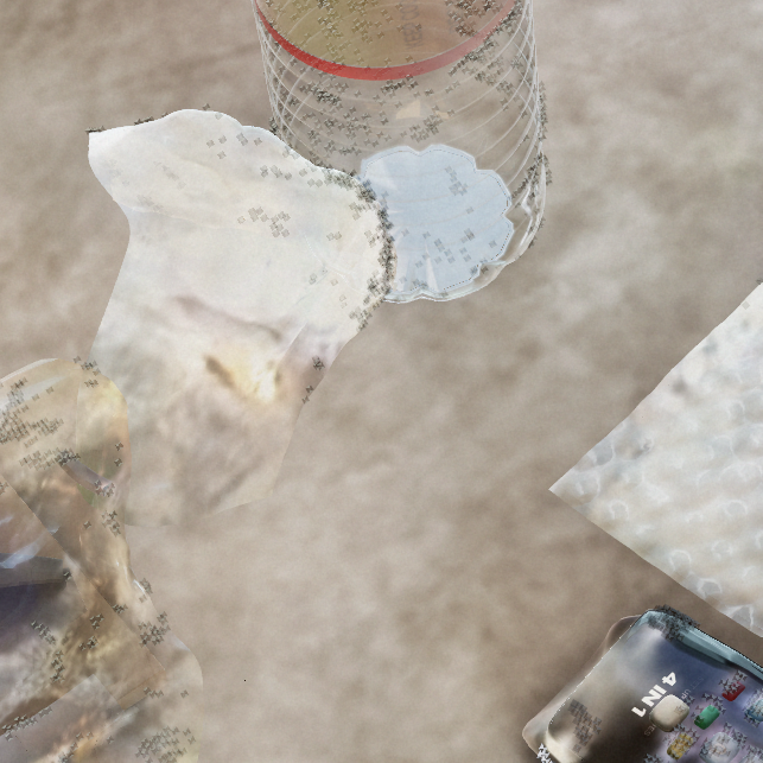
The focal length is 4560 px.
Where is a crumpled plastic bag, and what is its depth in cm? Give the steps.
Pixel: (247, 243)
Endpoints: (241, 124), (243, 504)
Apparent size = sqrt((243 - 241)^2 + (504 - 124)^2) = 380 px
Real size: about 9.2 cm
Depth = focal length * real size / apparent size = 4560 * 9.2 / 380 = 110.4 cm
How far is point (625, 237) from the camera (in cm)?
111.5
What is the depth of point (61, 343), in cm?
111.7
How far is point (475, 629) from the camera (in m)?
1.055
